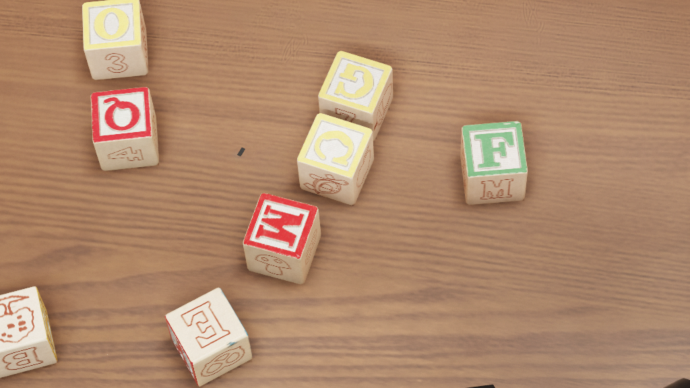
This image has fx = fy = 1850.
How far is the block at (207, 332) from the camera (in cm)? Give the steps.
Real size ~ 4.0 cm
Edges: (190, 301), (228, 371)
Apparent size = sqrt((228 - 190)**2 + (371 - 301)**2) = 80 px
Depth = focal length * real size / apparent size = 1850 * 4.0 / 80 = 92.5 cm
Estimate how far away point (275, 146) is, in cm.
95.8
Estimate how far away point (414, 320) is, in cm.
90.9
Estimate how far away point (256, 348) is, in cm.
90.6
